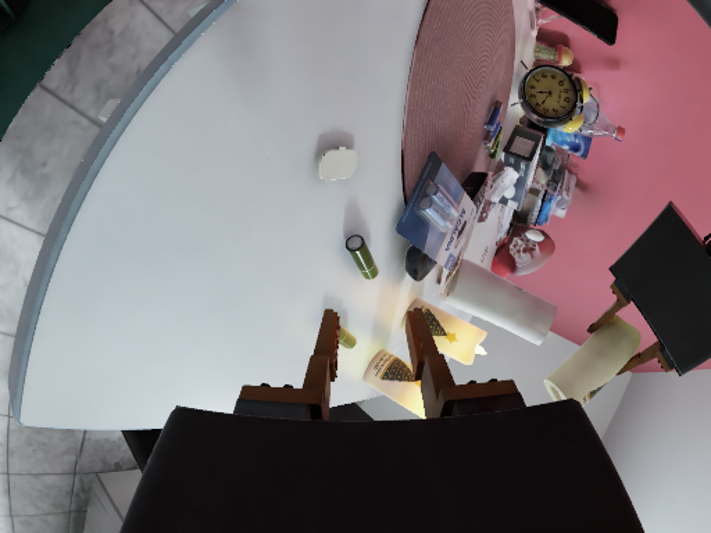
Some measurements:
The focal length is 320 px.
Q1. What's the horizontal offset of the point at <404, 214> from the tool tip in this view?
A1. right by 0.035 m

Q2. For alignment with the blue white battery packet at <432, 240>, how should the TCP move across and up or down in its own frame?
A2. right by 0.069 m, then down by 0.034 m

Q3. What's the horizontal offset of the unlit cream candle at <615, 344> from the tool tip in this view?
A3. right by 0.253 m

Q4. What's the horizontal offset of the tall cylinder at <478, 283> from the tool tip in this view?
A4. right by 0.202 m

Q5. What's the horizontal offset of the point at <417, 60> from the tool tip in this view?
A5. right by 0.036 m

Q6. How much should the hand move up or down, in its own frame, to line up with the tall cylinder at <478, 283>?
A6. down by 0.185 m

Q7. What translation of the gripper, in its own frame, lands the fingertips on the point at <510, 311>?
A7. right by 0.252 m, then down by 0.211 m, then forward by 0.272 m

